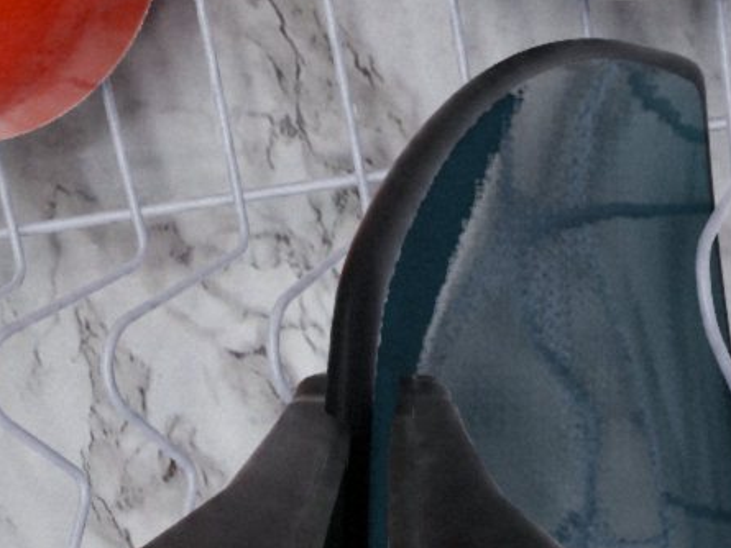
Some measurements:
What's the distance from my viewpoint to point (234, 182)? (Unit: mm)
Estimated at 336 millimetres.
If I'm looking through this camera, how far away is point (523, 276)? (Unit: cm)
Somewhere near 22.1 centimetres.
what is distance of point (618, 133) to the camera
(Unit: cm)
It's 25.1 centimetres away.
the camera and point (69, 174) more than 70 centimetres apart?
no
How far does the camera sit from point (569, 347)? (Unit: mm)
240 millimetres.
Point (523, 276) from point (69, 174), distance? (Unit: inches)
Looks like 7.4 inches.
